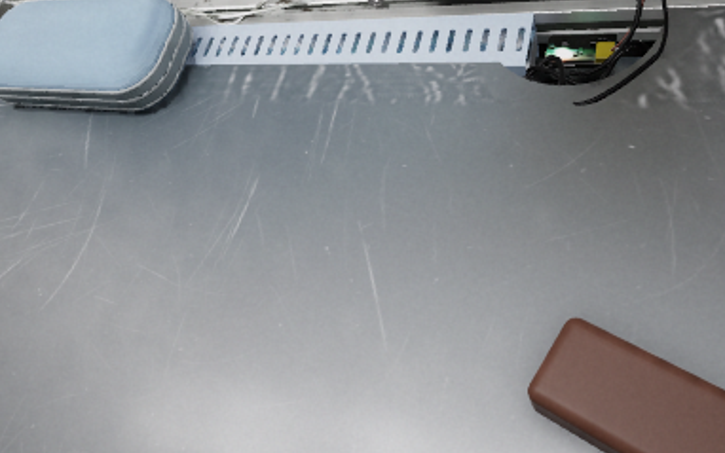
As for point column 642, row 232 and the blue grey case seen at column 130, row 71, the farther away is the blue grey case seen at column 130, row 71.
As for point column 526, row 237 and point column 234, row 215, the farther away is point column 234, row 215.
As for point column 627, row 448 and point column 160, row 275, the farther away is point column 160, row 275.
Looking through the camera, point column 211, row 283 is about 41 cm away.
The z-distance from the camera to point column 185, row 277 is 42 cm.
